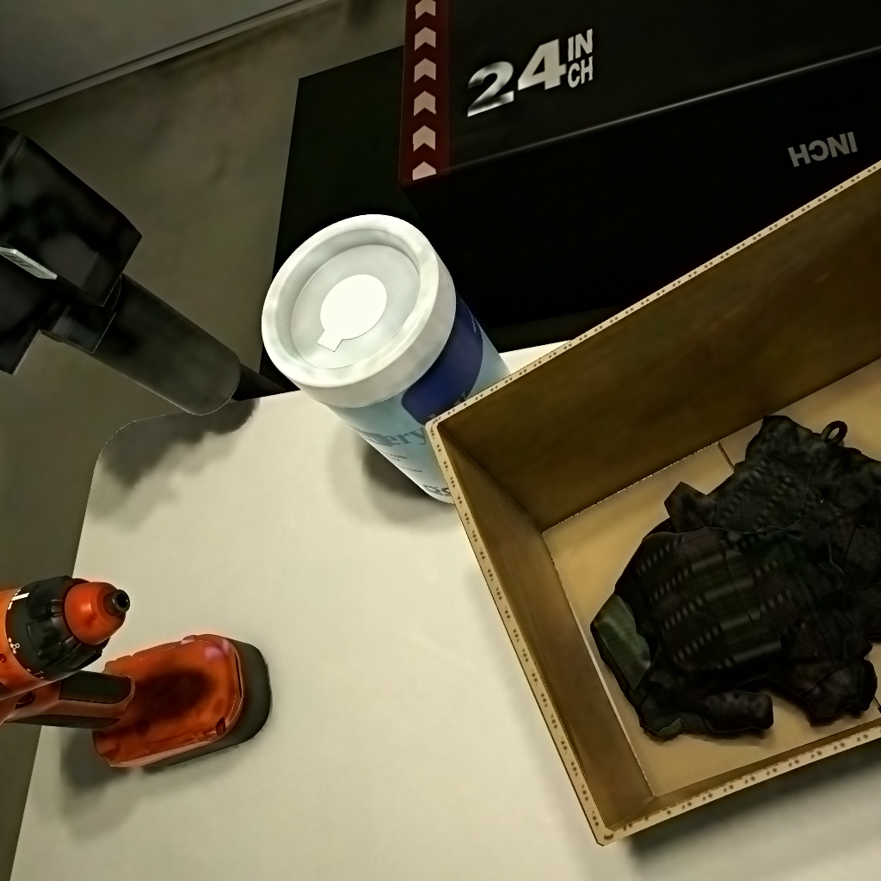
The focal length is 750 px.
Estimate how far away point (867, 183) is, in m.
0.32
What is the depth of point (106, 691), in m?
0.48
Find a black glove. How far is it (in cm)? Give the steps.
Pixel: (712, 586)
Edges: (590, 630), (844, 583)
Size in the image = sqrt((844 - 590)**2 + (630 - 583)**2) = 258 px
True size ~ 14.4 cm
Distance = focal length * true size / size in the image = 750 * 14.4 / 258 = 41.9 cm
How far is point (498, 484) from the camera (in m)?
0.43
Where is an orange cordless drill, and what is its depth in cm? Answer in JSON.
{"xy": [157, 685], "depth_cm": 53.0}
